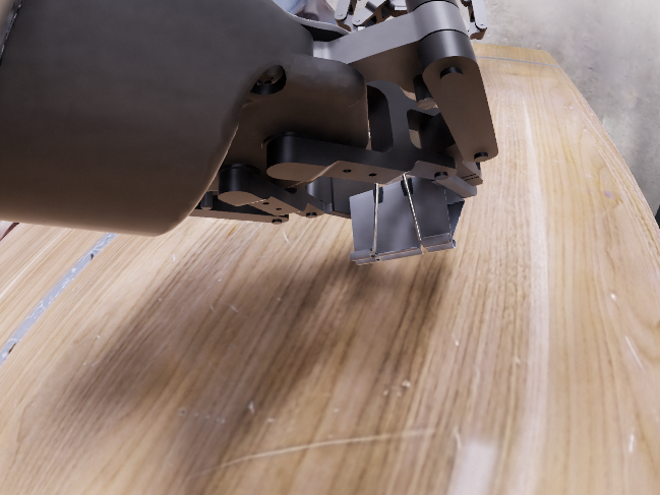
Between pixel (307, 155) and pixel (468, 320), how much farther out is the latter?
It's 0.083 m deeper.
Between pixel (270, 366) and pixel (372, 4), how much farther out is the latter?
It's 0.110 m deeper.
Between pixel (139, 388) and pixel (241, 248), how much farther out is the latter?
It's 0.081 m deeper.
